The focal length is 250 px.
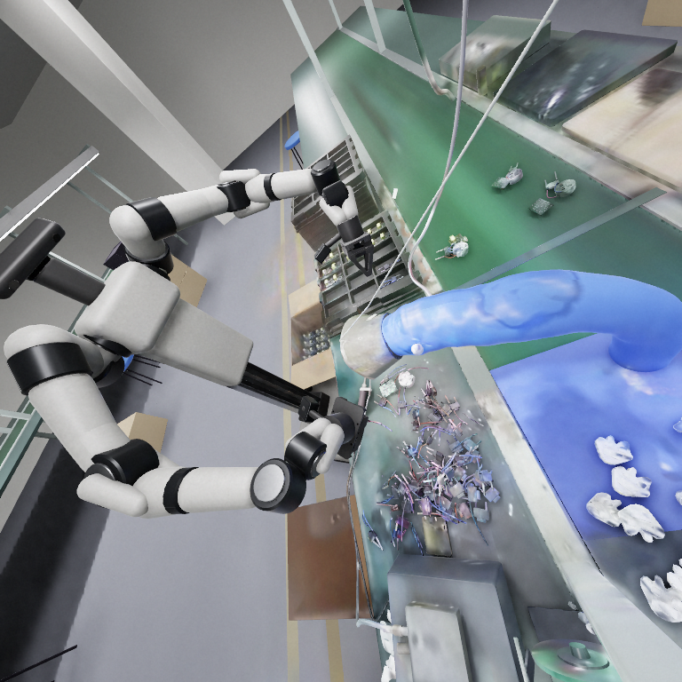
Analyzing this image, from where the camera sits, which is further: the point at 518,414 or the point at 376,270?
the point at 376,270

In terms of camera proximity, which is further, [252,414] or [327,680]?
[252,414]

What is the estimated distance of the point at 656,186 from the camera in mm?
555

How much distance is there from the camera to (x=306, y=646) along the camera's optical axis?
1134 millimetres

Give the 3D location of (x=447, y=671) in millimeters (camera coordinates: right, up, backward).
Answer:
(121, -376, -289)

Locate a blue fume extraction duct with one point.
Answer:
(641, 318)

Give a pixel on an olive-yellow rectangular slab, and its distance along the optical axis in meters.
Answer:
(441,543), 0.468 meters

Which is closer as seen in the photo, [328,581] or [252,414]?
[328,581]

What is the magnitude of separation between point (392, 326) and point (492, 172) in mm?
760

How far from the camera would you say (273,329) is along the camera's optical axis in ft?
7.782

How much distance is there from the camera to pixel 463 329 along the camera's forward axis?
39.4 cm

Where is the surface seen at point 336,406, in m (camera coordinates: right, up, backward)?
(-0.010, -0.129, -0.504)

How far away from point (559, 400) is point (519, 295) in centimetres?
27.4

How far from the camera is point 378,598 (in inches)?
19.19

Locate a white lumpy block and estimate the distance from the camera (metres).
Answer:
[599, 505], 0.382 metres

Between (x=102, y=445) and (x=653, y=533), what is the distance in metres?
0.814

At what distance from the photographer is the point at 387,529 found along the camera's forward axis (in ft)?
1.743

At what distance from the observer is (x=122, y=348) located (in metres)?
0.565

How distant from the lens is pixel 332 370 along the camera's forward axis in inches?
54.40

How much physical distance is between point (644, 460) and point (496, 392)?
8.42 inches
